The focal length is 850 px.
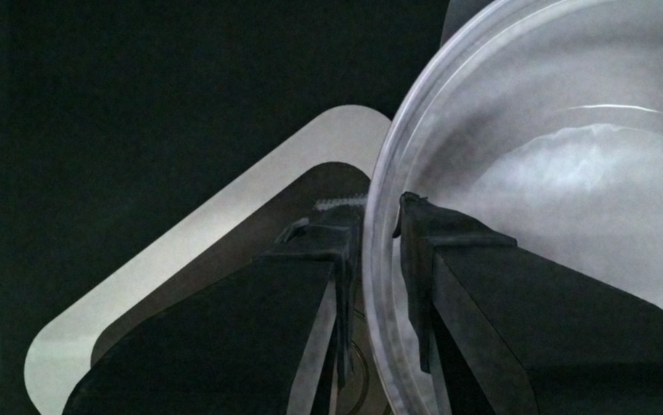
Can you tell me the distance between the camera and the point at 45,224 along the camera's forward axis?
1.078ft

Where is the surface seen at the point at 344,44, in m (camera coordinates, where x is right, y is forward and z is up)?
(0.005, 0.345, 0.065)

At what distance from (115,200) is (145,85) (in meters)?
0.048

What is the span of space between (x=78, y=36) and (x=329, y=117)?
4.60 inches

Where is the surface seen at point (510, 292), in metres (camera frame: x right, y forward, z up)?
(0.020, 0.096, -0.010)

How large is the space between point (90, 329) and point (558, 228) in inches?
6.47

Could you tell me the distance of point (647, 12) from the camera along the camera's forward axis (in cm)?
16.4

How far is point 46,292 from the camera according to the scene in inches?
12.68

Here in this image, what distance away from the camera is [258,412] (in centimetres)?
7.4

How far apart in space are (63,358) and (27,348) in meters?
0.042

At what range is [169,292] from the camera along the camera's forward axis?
28.7 centimetres

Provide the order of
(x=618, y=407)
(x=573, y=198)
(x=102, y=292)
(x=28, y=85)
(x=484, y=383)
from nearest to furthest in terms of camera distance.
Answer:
(x=618, y=407), (x=484, y=383), (x=573, y=198), (x=102, y=292), (x=28, y=85)

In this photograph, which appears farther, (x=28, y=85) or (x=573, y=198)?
(x=28, y=85)

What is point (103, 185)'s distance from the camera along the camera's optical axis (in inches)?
13.07

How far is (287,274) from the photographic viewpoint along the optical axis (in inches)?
4.41

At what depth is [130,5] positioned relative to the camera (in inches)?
13.80

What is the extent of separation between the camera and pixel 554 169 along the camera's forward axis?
197 millimetres

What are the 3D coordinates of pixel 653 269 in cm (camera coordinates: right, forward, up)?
(7.3, 19.0, -1.4)

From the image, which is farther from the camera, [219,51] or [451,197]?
[219,51]

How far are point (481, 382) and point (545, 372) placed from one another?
20 mm

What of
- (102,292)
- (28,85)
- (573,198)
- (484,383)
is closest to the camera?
(484,383)

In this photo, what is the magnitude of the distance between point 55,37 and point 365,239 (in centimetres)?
25.1

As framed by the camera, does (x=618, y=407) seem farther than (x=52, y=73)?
No
